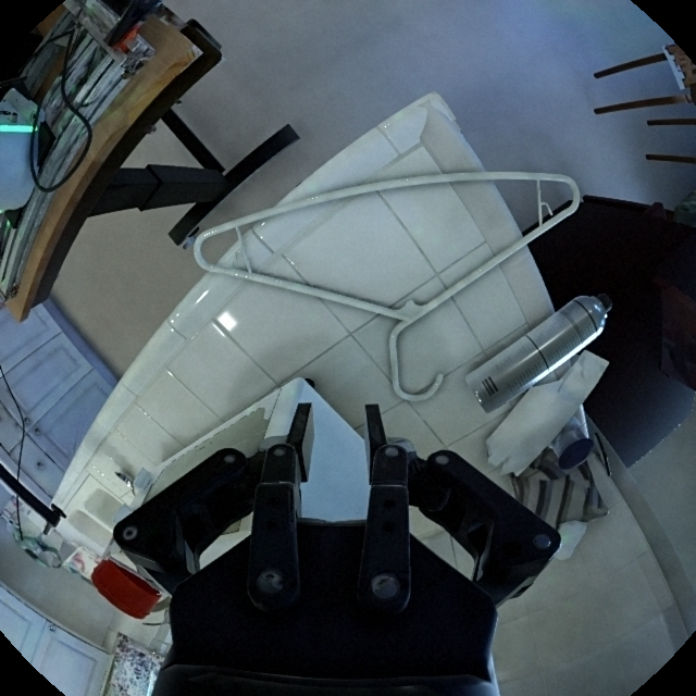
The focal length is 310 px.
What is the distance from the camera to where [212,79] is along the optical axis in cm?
81.9

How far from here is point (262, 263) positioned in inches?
11.72

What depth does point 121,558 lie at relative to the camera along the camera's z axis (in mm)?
269

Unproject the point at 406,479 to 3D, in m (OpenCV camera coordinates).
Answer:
(0.019, 0.044, 0.096)

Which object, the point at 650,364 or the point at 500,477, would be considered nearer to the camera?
the point at 500,477

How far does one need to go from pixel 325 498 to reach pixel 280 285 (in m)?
0.205

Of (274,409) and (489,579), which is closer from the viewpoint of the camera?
(489,579)

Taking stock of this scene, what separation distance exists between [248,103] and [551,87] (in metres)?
1.261

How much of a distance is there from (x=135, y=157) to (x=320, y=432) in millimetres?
1462

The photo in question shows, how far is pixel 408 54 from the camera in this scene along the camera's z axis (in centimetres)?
77.7

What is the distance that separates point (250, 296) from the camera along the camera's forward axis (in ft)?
1.030

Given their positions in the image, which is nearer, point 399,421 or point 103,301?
point 399,421

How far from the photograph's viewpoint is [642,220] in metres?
0.591

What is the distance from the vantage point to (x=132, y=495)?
53.8 cm

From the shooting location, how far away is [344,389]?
1.204 ft

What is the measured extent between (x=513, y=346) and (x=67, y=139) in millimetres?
618

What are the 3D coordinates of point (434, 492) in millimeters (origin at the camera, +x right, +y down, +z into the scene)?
(31, 52, 101)
